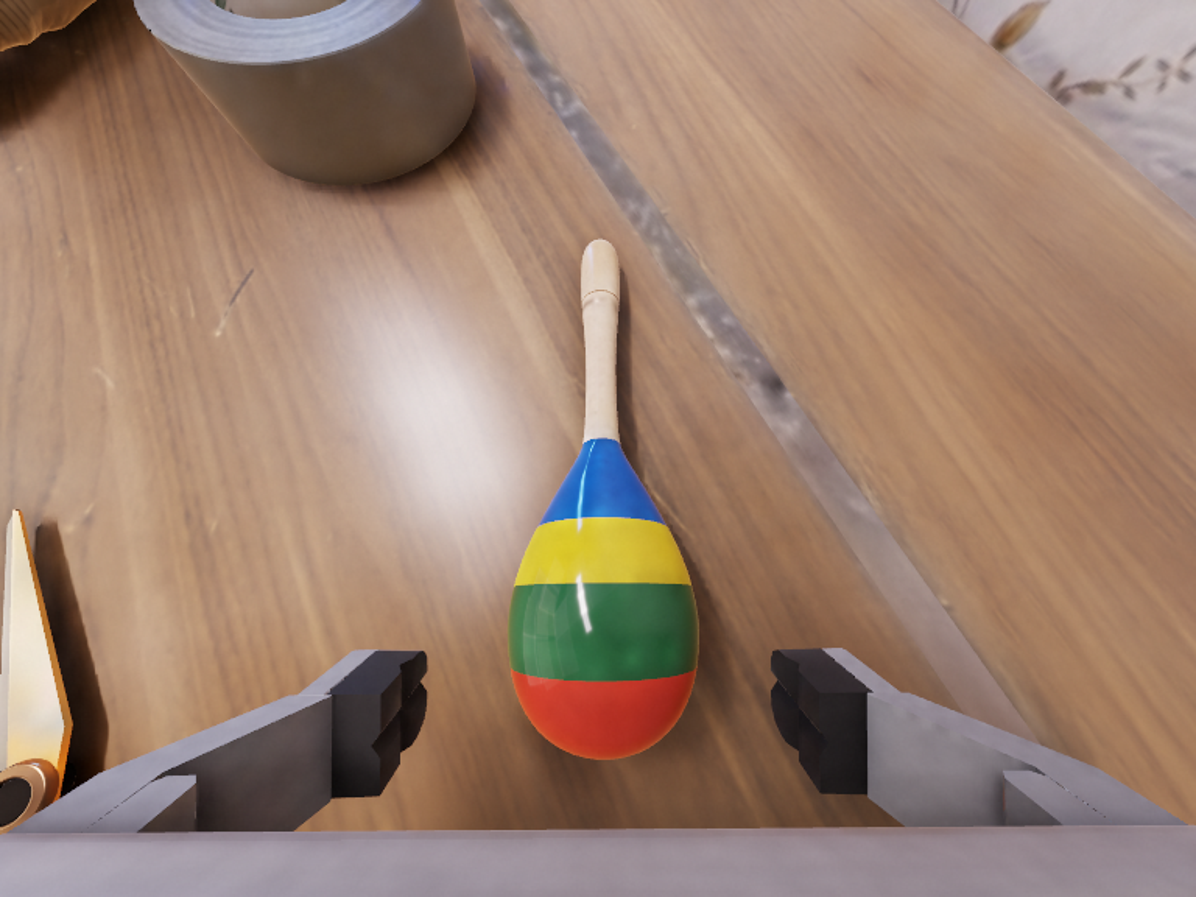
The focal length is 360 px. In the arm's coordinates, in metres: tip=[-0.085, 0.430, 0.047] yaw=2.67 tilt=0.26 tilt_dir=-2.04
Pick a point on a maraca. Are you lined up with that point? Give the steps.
Maraca: at (615, 583)
Going straight down, the gripper lands at: (597, 626)
Offset right in the image: about 0.004 m
Offset up in the image: about 0.020 m
Image right, in the arm's axes = (cos(yaw), sin(yaw)) = (cos(2.67), sin(2.67)) = (-0.891, 0.454)
Image up, in the arm's axes = (-sin(yaw), cos(yaw)) = (-0.454, -0.891)
Move = offset right * image right + offset up * image up = 0.004 * (-0.891, 0.454) + 0.020 * (-0.454, -0.891) = (-0.013, -0.016) m
Goal = tip + move = (-0.085, 0.430) + (-0.013, -0.016) = (-0.098, 0.414) m
Distance to move = sqrt((-0.013)^2 + (-0.016)^2) = 0.021 m
Lined up (within 0.02 m)? 0.021 >= 0.02, so no
